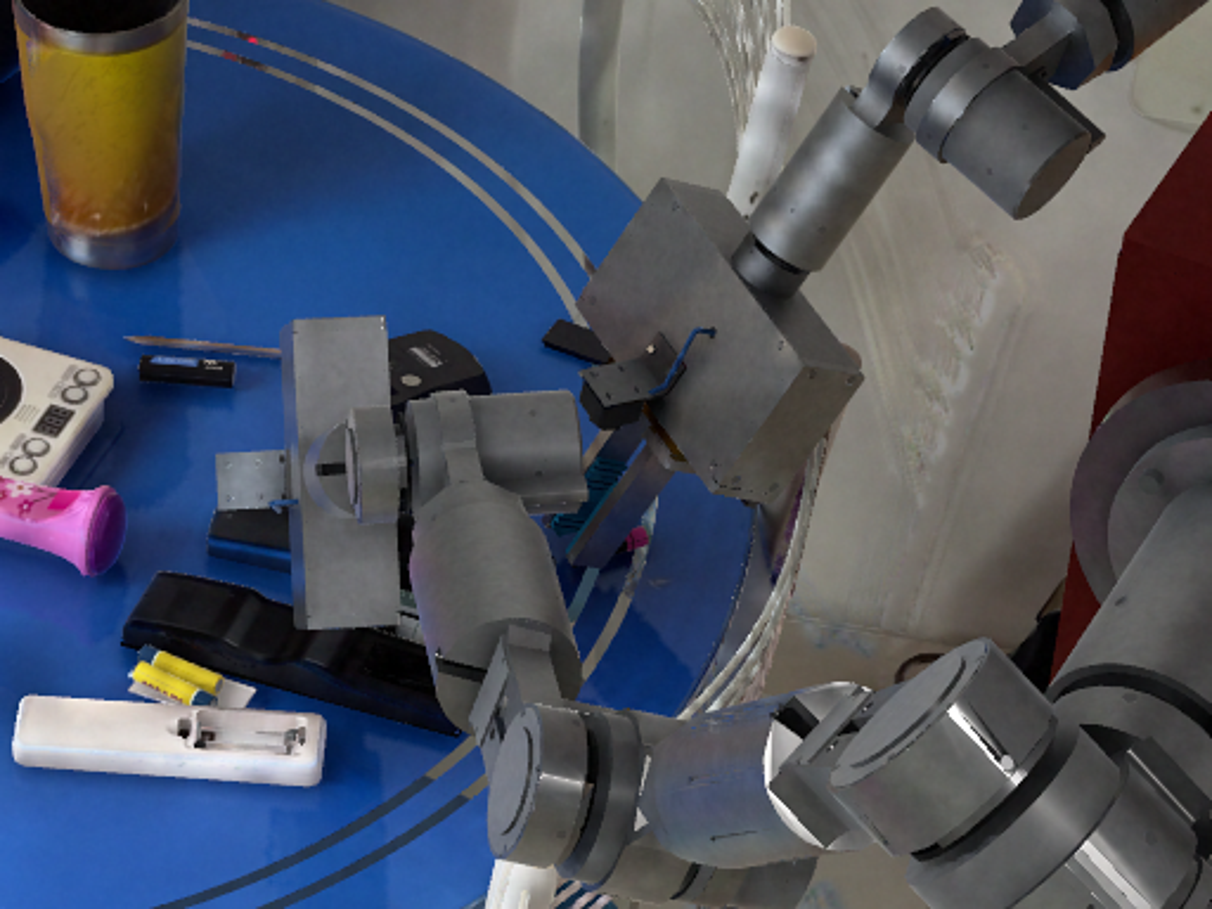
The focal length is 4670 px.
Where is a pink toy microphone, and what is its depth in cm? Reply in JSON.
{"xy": [84, 524], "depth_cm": 228.8}
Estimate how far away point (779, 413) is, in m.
2.223
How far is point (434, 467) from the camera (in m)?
2.004
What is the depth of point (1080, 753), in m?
1.542
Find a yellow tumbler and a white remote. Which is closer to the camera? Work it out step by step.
Yellow tumbler: at (100, 164), depth: about 245.1 cm
White remote: at (102, 742), depth: about 220.8 cm
Comparison: 220.8 < 245.1
Answer: white remote
